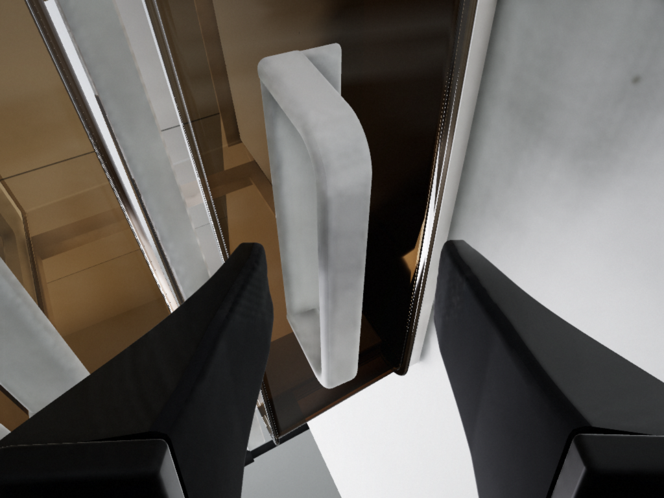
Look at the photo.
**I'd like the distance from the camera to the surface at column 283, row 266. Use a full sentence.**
The picture puts the surface at column 283, row 266 at a depth of 162 millimetres.

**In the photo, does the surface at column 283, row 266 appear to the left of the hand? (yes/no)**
yes

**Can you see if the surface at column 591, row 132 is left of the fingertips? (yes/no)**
no

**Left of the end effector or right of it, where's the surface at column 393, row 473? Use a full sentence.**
The lateral correction needed for the surface at column 393, row 473 is to the right.

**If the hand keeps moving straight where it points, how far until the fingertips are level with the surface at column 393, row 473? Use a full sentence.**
Only counting the approach direction, the surface at column 393, row 473 is forward of the fingertip plane by 162 millimetres.

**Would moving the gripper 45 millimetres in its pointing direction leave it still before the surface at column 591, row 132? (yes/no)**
no

